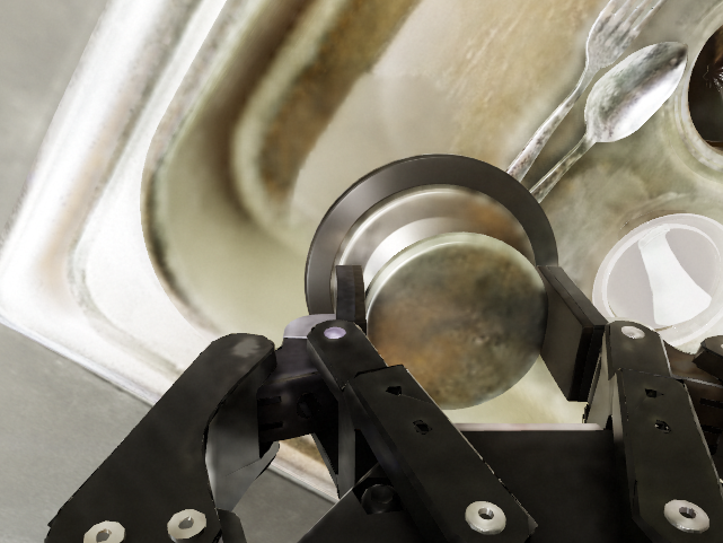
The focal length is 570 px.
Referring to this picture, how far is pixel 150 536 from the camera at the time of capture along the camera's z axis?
7.3 cm

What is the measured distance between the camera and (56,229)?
0.19 meters

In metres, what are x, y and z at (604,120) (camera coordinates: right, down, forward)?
(0.133, -0.083, 0.316)

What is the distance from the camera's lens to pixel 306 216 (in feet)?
1.08

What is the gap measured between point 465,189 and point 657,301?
24.1 centimetres

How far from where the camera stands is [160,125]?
7.30 inches

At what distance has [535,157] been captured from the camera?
1.022ft

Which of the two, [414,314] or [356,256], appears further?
[356,256]

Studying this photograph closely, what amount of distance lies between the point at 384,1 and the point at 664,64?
0.15m

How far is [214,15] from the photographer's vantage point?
6.82 inches

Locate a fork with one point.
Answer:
(607,25)

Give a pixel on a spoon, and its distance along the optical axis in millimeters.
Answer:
(605, 113), 315 millimeters

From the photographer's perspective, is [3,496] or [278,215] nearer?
[3,496]

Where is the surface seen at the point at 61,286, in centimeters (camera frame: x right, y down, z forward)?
(-10.8, 0.5, 20.5)

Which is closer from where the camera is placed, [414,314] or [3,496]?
[414,314]

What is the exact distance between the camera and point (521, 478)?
8.7 cm

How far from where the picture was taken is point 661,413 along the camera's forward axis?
0.299 feet

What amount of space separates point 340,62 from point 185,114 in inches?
5.32

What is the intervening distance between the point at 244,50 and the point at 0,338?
0.463ft
